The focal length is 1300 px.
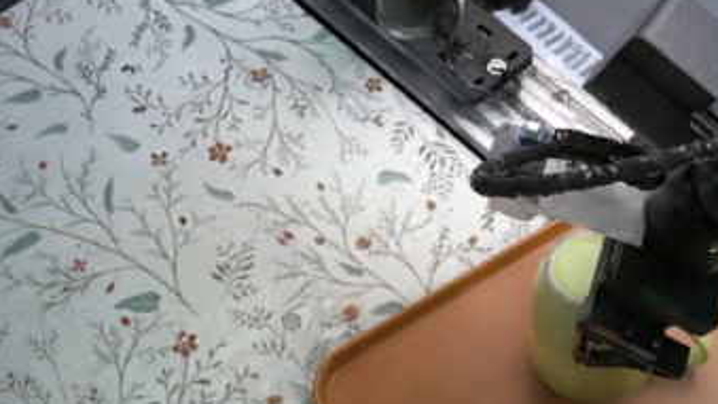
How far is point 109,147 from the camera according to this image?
1.027m

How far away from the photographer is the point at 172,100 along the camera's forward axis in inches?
41.09

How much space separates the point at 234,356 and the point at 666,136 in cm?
39.4

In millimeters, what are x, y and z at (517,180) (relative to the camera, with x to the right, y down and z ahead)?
(69, -9, 562)

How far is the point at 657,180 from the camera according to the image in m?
0.680

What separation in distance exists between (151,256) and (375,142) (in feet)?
0.612

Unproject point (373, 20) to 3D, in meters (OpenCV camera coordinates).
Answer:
(0.012, -0.144, 1.026)

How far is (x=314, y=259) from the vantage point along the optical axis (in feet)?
3.088

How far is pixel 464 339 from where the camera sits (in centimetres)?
88.1

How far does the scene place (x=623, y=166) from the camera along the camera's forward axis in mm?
537

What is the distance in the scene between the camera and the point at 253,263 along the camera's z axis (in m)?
0.947

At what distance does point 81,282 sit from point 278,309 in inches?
5.88

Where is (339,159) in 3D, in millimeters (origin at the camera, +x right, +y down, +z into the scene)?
(-14, -32, 988)

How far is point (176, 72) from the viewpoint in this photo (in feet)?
3.475

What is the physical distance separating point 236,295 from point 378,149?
156 millimetres

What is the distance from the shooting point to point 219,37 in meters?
1.075
